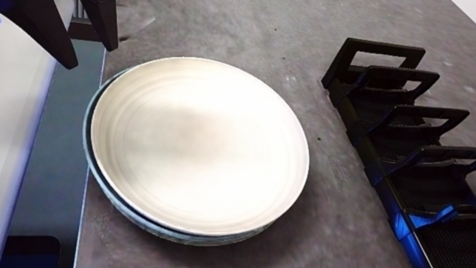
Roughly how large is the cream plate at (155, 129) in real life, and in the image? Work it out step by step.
Physical size ≈ 19.7 cm
Opposite edges: (93, 111), (305, 181)
Apparent size = sqrt((305 - 93)^2 + (181 - 111)^2) = 223 px
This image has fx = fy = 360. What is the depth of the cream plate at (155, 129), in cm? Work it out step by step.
Distance from the camera = focal length * physical size / apparent size = 360 * 19.7 / 223 = 31.8 cm
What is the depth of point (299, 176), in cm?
32.6
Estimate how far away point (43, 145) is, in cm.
117.2
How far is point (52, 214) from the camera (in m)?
1.028
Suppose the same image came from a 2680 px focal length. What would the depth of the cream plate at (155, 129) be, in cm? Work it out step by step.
Distance from the camera = focal length * physical size / apparent size = 2680 * 19.7 / 223 = 236.8 cm
